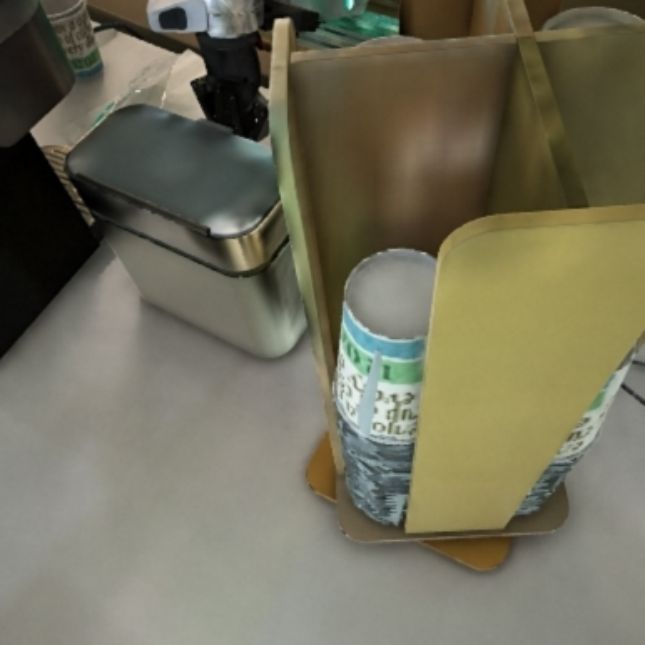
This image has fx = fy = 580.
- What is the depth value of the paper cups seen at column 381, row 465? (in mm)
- ~423 mm
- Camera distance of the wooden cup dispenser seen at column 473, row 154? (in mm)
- ~304 mm
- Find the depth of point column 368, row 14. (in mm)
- ~1243 mm
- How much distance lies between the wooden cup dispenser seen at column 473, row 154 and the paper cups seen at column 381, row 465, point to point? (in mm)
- ~228 mm
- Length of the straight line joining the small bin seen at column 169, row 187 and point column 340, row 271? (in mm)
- ~268 mm
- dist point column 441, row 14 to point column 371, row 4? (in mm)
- ~1120 mm
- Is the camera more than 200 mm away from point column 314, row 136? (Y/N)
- Y
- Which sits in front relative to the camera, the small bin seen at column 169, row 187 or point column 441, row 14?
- Point column 441, row 14
